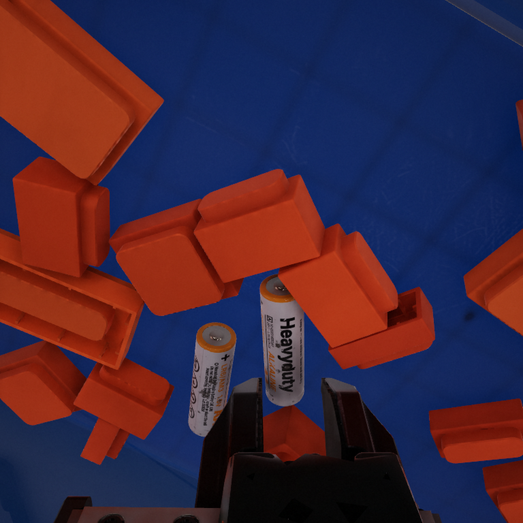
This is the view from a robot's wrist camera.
sideways alignment to the spot at <16, 400> (centimetres; count right as positive) = -11
jaw tip to the spot at <191, 405> distance (centimetres) = 4
the spot at <118, 331> sideways distance from gripper (centimetres; use signs: + is right) = -6
fingers to the spot at <118, 331> forward along the gripper's axis (centimetres) = 1
the spot at <16, 400> above/below tool axis (wrist cam) (centimetres; positive means up) = -2
